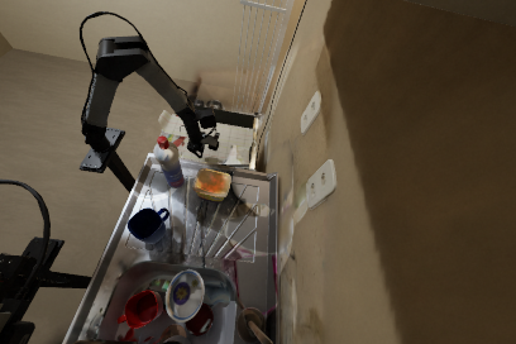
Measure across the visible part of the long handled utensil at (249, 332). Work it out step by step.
Physical size ~ 7.2 cm
Opposite edges: (239, 336), (265, 327)
Size in pixels = sqrt((265 - 239)**2 + (336 - 327)**2) = 28 px
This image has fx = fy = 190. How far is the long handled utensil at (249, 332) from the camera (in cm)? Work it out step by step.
Distance = focal length * physical size / size in pixels = 190 * 7.2 / 28 = 48.9 cm
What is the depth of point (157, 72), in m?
0.551
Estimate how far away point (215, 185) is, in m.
0.671
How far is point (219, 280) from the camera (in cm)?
70.8
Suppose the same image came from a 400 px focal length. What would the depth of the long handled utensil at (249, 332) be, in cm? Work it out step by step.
Distance = focal length * physical size / size in pixels = 400 * 7.2 / 28 = 102.9 cm
